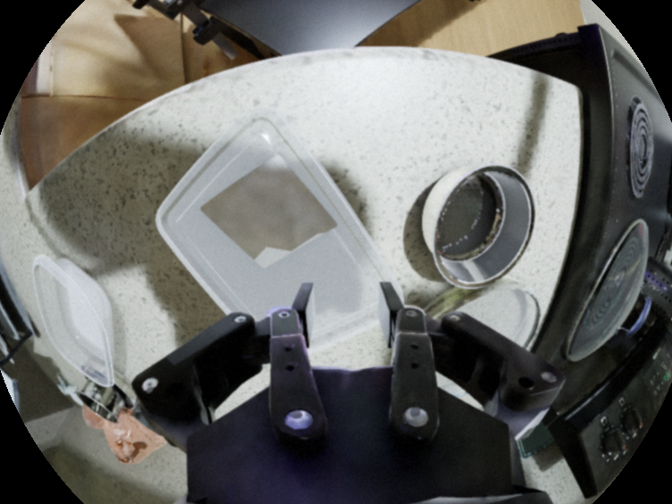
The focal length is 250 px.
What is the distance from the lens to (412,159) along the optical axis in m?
0.187

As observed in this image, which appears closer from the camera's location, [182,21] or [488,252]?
[488,252]

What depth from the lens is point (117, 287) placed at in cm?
21.4

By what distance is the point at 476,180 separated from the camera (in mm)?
197

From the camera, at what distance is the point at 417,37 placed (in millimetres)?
762

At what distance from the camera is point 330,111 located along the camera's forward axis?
167 mm

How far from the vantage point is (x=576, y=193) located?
21.0 cm

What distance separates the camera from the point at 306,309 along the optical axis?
10.9 centimetres

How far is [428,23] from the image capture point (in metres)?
0.724

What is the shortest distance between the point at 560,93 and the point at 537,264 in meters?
0.221

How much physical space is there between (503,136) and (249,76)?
231 mm

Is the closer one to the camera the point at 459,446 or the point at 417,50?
the point at 459,446

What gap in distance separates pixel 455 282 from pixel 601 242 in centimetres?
24.7

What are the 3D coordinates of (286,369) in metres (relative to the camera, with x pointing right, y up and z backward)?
(-0.013, -0.032, -0.060)

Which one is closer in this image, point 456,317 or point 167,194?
point 456,317

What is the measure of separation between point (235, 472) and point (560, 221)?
1.242 feet

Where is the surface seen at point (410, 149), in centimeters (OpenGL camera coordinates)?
(6.1, 8.4, -18.4)

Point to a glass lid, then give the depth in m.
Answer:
[611,293], 0.200 m
